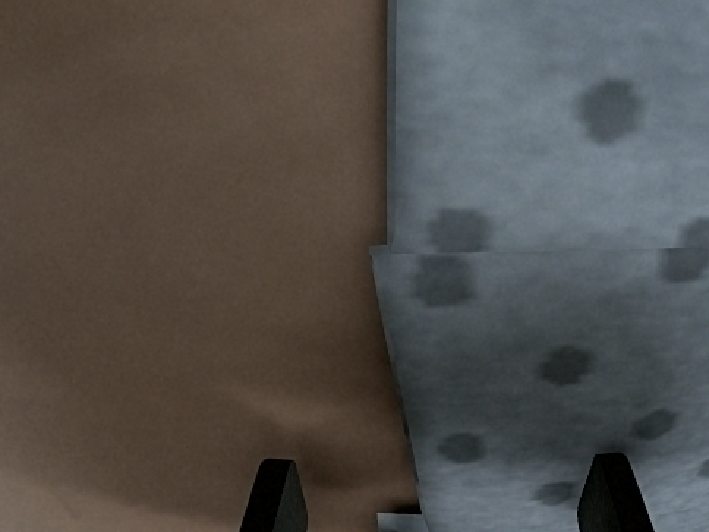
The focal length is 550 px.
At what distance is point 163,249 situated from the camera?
86mm

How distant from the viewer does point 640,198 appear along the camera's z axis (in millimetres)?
65

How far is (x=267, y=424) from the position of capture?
0.104 metres

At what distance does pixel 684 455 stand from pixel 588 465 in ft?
0.069

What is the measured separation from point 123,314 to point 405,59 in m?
0.068

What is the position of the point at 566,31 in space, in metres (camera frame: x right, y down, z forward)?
(0.024, -0.027, 0.056)

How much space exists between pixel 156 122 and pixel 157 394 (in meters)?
0.056

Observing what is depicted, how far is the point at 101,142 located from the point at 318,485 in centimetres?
8.1

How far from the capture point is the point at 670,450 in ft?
0.295

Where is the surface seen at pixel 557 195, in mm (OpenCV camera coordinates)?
(26, -9, 67)

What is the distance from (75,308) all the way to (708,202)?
0.356 ft

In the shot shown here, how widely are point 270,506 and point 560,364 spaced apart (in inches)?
2.14

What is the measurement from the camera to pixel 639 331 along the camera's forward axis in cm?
7.6

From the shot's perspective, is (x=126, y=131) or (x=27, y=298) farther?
(x=27, y=298)

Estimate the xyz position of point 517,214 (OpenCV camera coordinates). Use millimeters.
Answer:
(21, -7, 69)

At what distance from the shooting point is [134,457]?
4.65 inches

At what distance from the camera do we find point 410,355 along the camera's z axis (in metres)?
0.083

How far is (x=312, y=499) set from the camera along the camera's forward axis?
116 millimetres

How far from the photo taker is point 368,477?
4.29 inches
